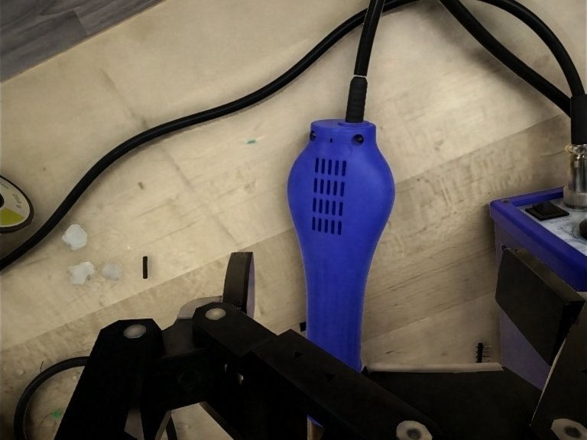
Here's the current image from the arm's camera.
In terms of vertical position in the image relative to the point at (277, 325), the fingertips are further up.
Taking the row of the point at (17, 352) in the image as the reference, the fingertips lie above it.
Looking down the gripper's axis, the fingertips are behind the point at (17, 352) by 9 cm.
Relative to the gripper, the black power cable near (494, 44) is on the right.
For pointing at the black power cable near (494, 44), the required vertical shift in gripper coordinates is up.
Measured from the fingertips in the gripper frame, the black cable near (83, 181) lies 14 cm left, 1 cm up and 8 cm forward.
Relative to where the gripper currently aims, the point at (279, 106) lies 3 cm left and 5 cm up.
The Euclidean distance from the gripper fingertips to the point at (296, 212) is 7 cm.
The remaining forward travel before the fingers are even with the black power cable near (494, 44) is 8 cm.
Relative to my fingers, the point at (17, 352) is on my left.
